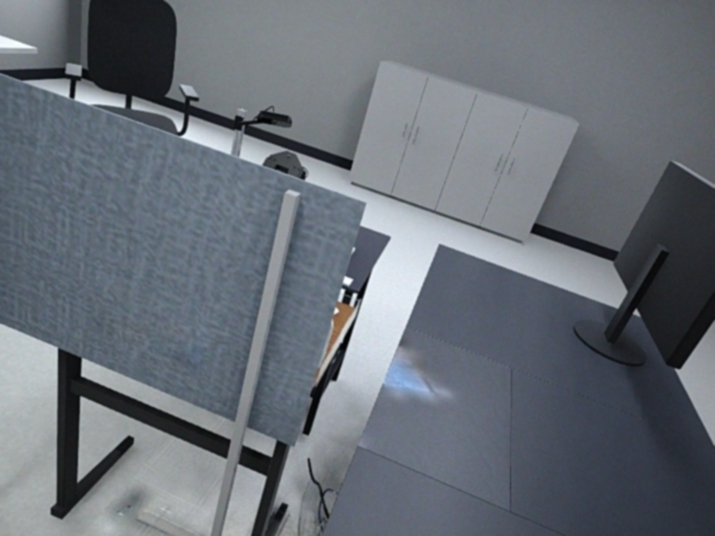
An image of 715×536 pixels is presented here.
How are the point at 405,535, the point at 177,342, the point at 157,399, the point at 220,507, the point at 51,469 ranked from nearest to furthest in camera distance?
the point at 405,535, the point at 177,342, the point at 220,507, the point at 51,469, the point at 157,399

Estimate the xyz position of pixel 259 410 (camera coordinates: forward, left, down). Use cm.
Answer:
(98.4, 18.9, 27.5)

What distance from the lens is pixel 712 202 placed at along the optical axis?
45.56 inches

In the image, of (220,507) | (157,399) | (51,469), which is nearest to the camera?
(220,507)

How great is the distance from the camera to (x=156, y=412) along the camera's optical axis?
1135mm

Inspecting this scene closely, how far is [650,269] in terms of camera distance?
1.301 meters

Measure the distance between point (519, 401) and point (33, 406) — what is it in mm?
1476

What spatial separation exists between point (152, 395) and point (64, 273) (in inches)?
36.66

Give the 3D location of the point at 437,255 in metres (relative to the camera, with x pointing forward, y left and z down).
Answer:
(1.656, -0.258, -0.041)

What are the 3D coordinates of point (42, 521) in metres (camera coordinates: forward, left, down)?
(1.315, 0.811, 0.653)

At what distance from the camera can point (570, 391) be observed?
1.157 metres

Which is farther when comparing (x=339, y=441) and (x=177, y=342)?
(x=339, y=441)

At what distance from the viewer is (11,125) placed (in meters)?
0.881

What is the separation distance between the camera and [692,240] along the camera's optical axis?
1186 mm

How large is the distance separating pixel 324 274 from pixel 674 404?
3.150 feet

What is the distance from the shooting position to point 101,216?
2.969ft

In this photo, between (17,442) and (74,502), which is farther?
(17,442)

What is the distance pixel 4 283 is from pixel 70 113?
1.363 feet

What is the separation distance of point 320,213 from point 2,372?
1.503 m

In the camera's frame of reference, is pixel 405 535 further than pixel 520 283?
No

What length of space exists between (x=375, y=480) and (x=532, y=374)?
548mm

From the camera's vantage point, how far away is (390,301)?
9.336ft

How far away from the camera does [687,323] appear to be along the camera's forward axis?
1078 millimetres
